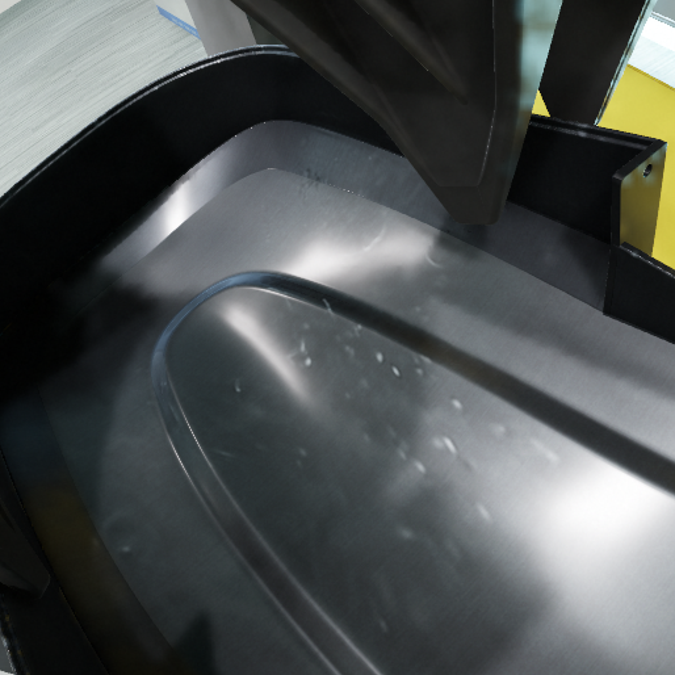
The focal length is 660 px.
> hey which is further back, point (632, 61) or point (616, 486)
point (632, 61)
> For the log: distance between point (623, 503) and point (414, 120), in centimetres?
roughly 8.3 cm
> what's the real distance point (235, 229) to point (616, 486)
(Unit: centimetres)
roughly 13.6 cm
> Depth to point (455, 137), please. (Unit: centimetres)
roughly 11.2 cm
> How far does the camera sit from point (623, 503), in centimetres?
roughly 11.6 cm
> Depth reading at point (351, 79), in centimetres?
roughly 11.3 cm
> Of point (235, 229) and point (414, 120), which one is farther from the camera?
point (235, 229)
